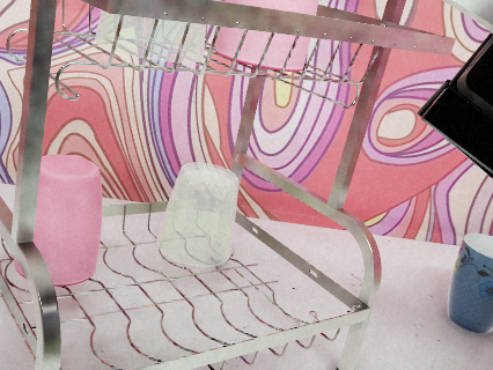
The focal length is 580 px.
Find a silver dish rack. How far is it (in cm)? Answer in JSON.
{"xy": [264, 19], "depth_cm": 33.8}
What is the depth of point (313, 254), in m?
0.818
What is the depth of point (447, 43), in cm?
44.5
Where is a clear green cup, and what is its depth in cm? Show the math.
Location: (199, 193)
Edges: (189, 264), (214, 165)
Size in the image = sqrt((214 - 189)^2 + (264 - 165)^2) = 102 px
True size ≈ 11.1 cm
Distance from the camera = focal length * true size / size in the image = 580 * 11.1 / 102 = 63.1 cm
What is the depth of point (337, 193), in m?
0.559
